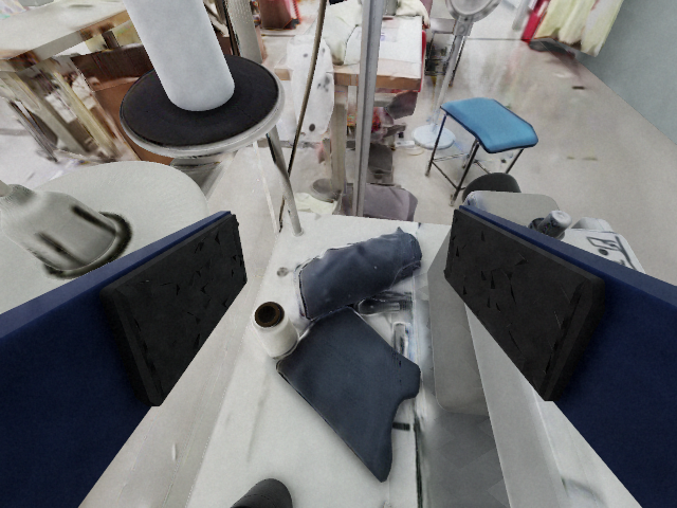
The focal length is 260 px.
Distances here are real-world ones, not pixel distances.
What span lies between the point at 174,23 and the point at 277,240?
14.32 inches

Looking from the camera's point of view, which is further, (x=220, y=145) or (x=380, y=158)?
(x=380, y=158)

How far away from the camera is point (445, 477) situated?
29.3cm

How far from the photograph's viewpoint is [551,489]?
14.2 centimetres

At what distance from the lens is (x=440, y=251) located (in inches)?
15.19

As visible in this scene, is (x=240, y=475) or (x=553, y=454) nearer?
(x=553, y=454)

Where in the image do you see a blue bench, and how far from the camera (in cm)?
(491,122), 139.4 cm

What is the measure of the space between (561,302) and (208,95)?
0.734 ft

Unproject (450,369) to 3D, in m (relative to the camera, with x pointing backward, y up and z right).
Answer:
(-0.301, -0.135, 0.130)

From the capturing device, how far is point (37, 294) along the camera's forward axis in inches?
4.85

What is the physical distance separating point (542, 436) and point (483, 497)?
213mm

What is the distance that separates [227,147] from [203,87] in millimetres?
43

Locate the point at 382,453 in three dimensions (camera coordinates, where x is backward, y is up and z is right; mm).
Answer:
(-296, -228, 50)

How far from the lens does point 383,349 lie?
362mm

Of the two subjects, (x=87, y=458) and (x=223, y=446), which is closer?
(x=87, y=458)

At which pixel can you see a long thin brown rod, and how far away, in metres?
(316,42), 0.254 metres

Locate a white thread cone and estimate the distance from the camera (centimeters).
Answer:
[190,53], 16.0 centimeters

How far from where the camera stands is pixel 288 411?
13.10 inches

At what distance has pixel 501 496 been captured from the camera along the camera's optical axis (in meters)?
0.284

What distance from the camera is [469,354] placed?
0.848 feet
